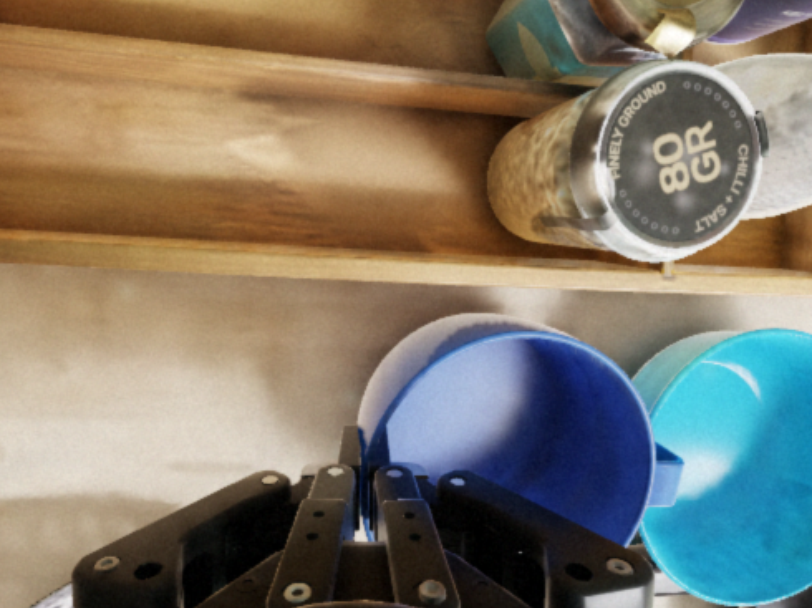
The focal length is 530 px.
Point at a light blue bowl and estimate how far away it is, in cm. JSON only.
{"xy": [771, 496], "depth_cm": 25.3}
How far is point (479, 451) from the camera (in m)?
0.233
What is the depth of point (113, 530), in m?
0.221
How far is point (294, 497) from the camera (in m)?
0.154
